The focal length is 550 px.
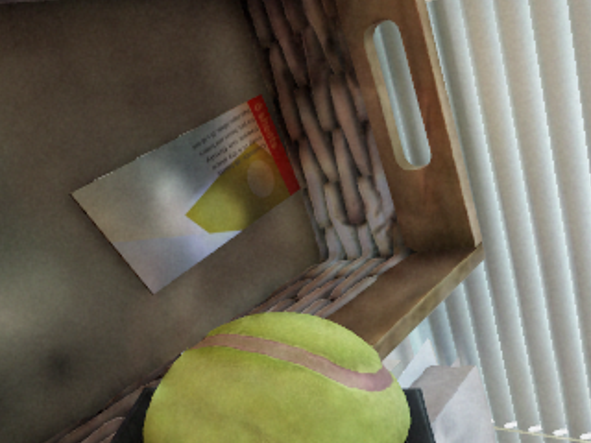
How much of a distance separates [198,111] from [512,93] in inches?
7.14

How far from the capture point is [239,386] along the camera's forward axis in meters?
0.104

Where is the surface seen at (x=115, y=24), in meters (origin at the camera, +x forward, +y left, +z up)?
(0.281, 0.085, 0.092)

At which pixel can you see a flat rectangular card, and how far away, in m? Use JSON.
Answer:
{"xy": [157, 191], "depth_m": 0.283}

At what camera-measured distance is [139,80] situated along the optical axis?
0.287m

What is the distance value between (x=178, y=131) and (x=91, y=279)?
9.1 cm

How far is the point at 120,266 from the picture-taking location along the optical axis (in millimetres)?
266

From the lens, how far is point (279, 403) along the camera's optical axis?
0.332 ft

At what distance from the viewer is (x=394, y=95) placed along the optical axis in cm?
37.5

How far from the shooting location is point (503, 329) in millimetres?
380

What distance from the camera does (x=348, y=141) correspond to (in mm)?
323

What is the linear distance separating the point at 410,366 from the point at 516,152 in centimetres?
15.4

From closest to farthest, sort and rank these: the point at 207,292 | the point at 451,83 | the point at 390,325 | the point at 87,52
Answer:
the point at 390,325
the point at 87,52
the point at 207,292
the point at 451,83

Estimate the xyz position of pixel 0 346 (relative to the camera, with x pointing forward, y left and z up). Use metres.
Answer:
(0.225, 0.118, -0.051)

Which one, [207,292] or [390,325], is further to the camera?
[207,292]

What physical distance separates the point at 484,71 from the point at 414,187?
8.9 cm

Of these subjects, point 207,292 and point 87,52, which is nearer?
point 87,52

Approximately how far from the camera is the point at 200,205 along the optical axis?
301 millimetres
